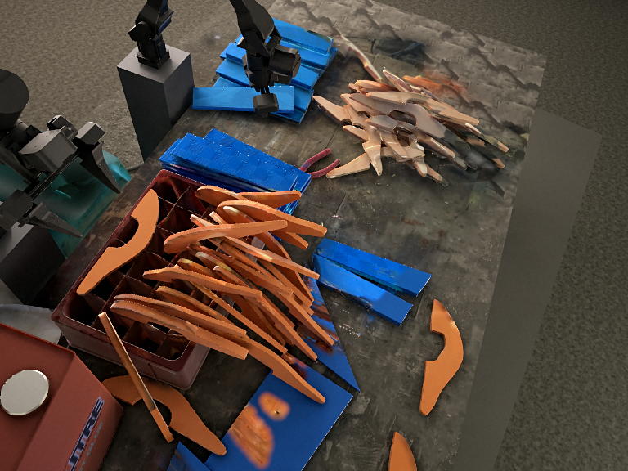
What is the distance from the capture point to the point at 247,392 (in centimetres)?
104.4

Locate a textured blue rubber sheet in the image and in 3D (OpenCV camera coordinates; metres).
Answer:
(204, 154), at (-0.256, -0.189, 1.191)

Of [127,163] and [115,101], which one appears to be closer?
[127,163]

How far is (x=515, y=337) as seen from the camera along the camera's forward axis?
6.157 ft

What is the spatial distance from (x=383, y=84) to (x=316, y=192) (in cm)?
41.4

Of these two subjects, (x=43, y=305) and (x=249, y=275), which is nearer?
(x=249, y=275)

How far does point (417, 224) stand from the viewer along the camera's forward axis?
1.316 m

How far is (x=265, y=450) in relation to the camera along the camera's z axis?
970 millimetres

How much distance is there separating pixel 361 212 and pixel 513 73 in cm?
81.5

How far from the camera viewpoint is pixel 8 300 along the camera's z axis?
115.9 cm

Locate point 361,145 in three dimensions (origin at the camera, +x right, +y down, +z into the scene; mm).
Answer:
(136, -255, 1449)

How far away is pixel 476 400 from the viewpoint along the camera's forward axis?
5.691 ft

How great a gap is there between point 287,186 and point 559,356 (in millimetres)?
1301

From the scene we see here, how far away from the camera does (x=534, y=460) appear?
164.3 cm

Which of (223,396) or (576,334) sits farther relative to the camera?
(576,334)

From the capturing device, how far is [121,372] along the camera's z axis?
104.3 centimetres

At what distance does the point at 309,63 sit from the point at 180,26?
1441 mm

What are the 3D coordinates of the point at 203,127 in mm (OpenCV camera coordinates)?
(-312, -303, 1432)
